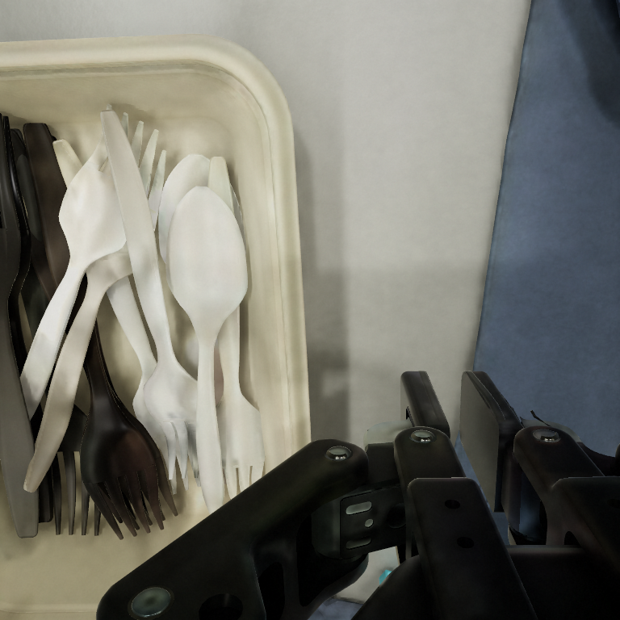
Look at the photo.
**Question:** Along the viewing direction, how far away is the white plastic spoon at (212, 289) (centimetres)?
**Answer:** 21.8 centimetres

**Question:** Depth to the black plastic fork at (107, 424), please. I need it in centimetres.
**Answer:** 23.7 centimetres

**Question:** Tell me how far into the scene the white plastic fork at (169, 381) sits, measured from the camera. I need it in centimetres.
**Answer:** 23.8 centimetres

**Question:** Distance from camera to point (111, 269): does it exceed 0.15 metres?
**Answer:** yep

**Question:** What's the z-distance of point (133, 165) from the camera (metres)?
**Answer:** 0.200 metres

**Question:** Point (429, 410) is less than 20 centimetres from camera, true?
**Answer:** yep

